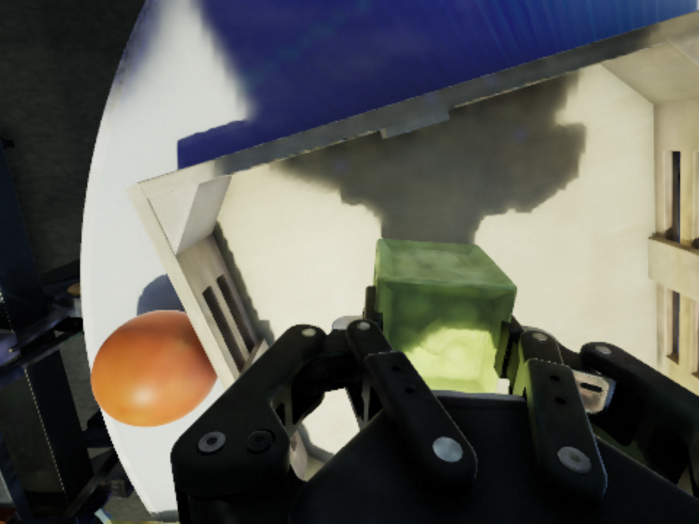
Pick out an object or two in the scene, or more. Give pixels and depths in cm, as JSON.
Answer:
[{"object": "orange fruit", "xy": [163, 348], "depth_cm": 20.7}]

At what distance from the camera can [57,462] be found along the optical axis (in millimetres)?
371

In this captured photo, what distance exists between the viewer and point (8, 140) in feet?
4.14

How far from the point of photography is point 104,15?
1142 mm

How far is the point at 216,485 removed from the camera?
2.82 inches

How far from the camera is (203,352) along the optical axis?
222mm

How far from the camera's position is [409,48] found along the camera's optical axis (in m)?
0.20

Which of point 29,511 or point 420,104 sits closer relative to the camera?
point 420,104

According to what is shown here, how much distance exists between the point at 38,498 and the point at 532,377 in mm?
524

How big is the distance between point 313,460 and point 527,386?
252 millimetres

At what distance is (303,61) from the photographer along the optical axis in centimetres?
20.7

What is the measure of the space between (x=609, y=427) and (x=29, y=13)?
172.1 cm

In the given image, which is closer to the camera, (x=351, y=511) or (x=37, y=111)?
(x=351, y=511)

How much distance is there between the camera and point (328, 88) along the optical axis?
0.691 feet

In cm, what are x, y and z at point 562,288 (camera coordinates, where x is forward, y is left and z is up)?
(23.9, -14.9, -1.9)

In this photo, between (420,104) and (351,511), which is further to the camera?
(420,104)

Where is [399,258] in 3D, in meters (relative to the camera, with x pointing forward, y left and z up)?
(0.163, -0.024, 0.002)

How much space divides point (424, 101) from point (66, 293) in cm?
39.6
